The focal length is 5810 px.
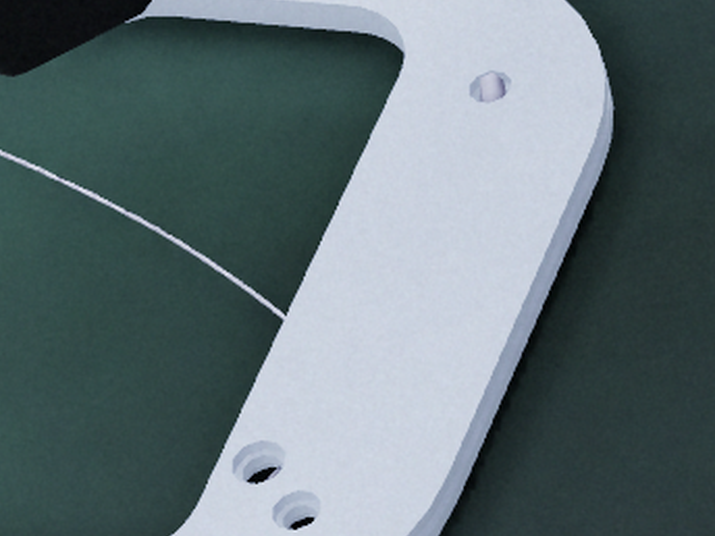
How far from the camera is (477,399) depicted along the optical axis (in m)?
0.537

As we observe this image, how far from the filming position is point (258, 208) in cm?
56.8

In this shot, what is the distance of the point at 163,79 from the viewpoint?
1.916ft

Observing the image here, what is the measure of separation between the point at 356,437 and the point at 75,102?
64mm

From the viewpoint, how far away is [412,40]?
57.2cm

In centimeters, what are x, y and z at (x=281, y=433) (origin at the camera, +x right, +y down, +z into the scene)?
(-0.7, 1.5, 54.0)

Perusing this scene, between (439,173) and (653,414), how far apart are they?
37 mm

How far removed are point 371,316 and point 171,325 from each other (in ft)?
0.075

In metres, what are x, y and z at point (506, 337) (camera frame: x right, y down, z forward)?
(0.014, 0.006, 0.542)

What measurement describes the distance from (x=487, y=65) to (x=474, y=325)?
0.034 metres

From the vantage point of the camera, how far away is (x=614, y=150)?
56.1cm

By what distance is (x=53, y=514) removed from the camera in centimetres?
54.7

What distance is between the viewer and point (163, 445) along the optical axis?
549 mm

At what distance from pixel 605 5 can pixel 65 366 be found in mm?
65

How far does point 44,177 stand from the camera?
57.9 centimetres

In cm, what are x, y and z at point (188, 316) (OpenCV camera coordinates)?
(-1.6, 0.5, 56.0)

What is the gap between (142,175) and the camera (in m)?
0.575
